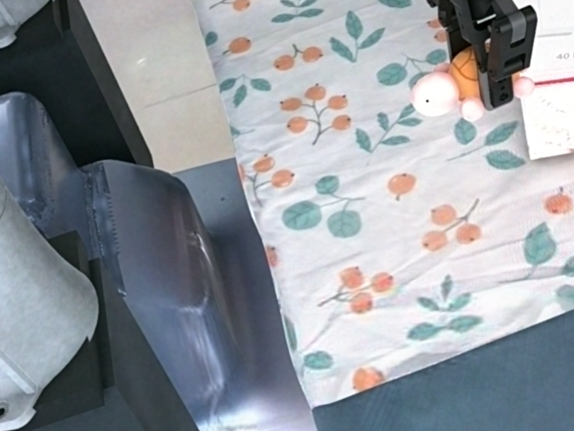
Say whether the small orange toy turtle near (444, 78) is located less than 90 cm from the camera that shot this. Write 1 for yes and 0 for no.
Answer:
1
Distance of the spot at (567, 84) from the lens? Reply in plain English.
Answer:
In camera coordinates, the spot at (567, 84) has a depth of 79 cm.
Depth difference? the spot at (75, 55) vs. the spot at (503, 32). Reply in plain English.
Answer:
Behind the spot at (503, 32), at a greater camera distance, sits the spot at (75, 55), by 59 cm.
